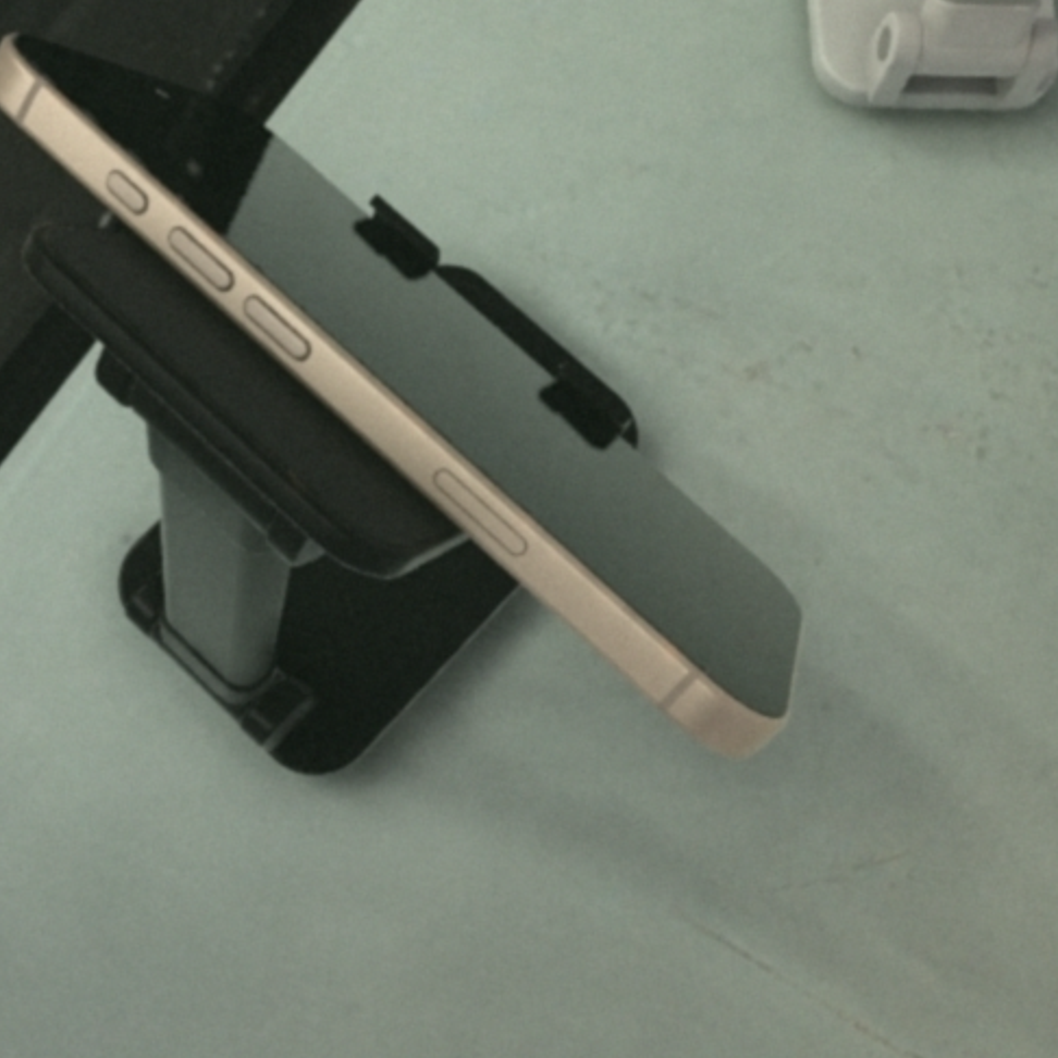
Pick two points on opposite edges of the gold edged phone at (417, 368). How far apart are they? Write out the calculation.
True size: about 14.5 cm
Opposite edges: (63, 45), (790, 708)
Size in the image = sqrt((790 - 63)^2 + (708 - 45)^2) = 984 px
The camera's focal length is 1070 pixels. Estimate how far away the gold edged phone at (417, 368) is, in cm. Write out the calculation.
Distance = focal length * true size / size in the image = 1070 * 14.5 / 984 = 15.8 cm
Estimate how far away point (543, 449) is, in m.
0.16
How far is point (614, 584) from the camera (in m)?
0.14
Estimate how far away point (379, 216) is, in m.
0.21
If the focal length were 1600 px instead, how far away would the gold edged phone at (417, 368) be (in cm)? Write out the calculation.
Distance = focal length * true size / size in the image = 1600 * 14.5 / 984 = 23.6 cm
